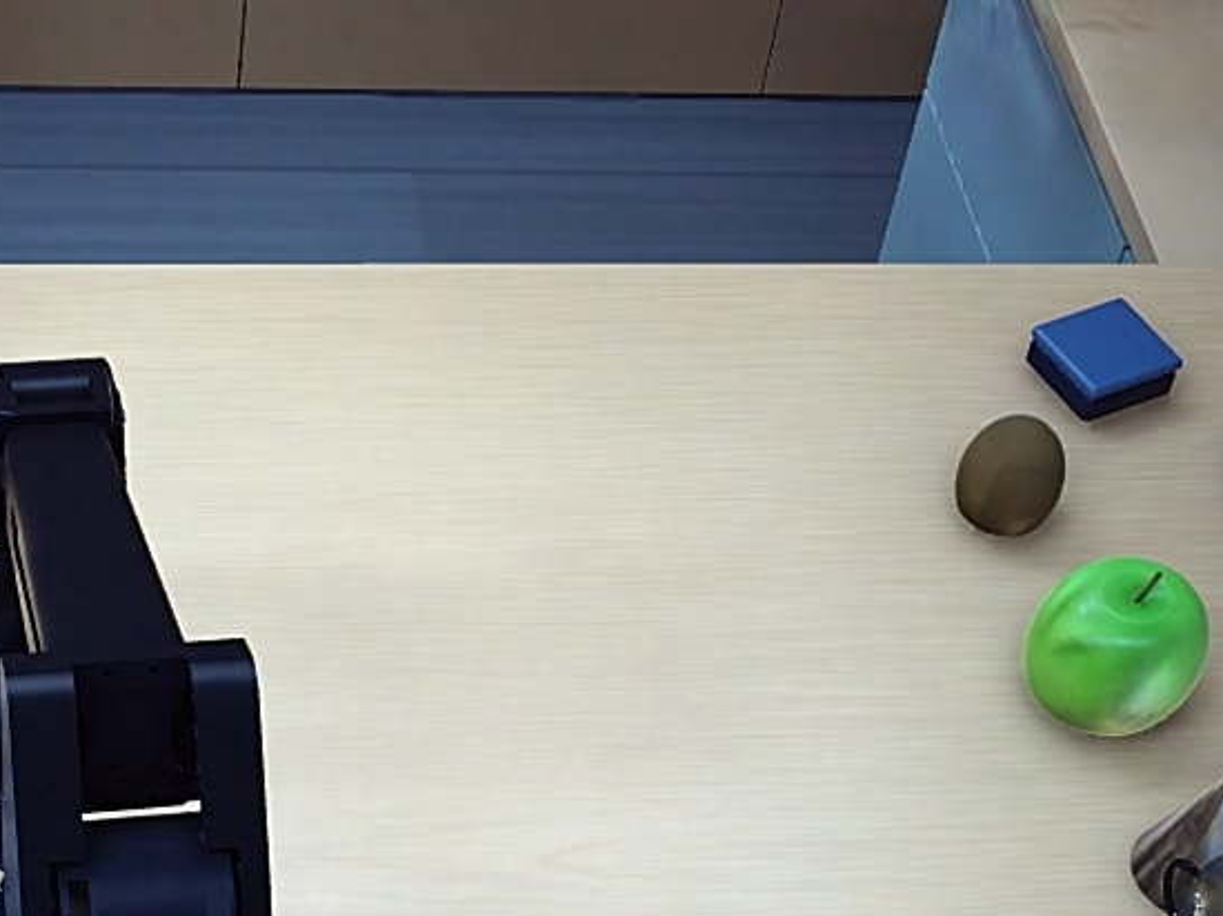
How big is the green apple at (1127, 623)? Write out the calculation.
True span ~ 8.7 cm
Edge pixels: (1075, 728), (1158, 562)
Span in the image = sqrt((1158 - 1075)**2 + (728 - 562)**2) = 186 px
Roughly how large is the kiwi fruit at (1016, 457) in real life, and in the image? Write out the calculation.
True span ~ 6.1 cm
Edge pixels: (991, 533), (1030, 416)
Span in the image = sqrt((1030 - 991)**2 + (533 - 416)**2) = 123 px
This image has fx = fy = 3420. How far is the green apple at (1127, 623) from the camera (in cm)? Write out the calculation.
Distance = focal length * true span / span in the image = 3420 * 8.7 / 186 = 160.0 cm
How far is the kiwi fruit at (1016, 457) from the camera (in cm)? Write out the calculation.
Distance = focal length * true span / span in the image = 3420 * 6.1 / 123 = 169.6 cm
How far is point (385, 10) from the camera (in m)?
3.026
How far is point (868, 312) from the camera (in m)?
1.818
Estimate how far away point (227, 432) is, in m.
1.706
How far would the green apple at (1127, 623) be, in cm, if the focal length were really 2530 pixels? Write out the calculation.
Distance = focal length * true span / span in the image = 2530 * 8.7 / 186 = 118.3 cm
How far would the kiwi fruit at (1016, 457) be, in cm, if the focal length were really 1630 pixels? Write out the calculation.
Distance = focal length * true span / span in the image = 1630 * 6.1 / 123 = 80.8 cm
